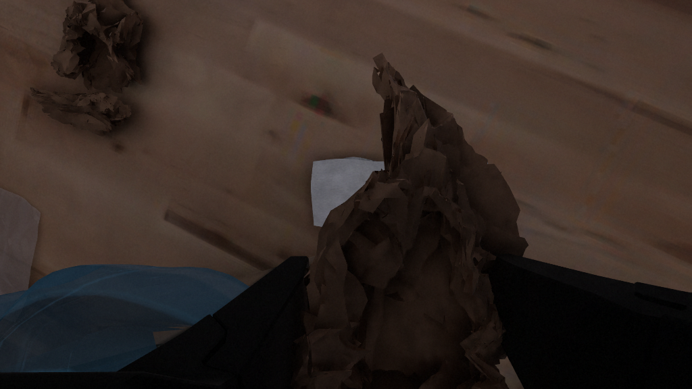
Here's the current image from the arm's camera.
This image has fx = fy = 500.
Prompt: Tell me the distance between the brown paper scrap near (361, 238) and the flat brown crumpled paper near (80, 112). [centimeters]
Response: Around 37.8 centimeters.

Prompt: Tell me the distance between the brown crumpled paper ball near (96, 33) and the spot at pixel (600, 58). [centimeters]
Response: Around 34.8 centimeters.

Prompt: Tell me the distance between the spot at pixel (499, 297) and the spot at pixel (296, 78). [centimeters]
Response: Around 29.6 centimeters.

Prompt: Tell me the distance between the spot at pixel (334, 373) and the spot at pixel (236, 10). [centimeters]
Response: Around 34.1 centimeters.

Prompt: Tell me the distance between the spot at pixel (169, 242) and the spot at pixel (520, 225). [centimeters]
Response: Around 27.4 centimeters.

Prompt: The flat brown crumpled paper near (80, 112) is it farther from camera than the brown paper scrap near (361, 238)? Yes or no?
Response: yes

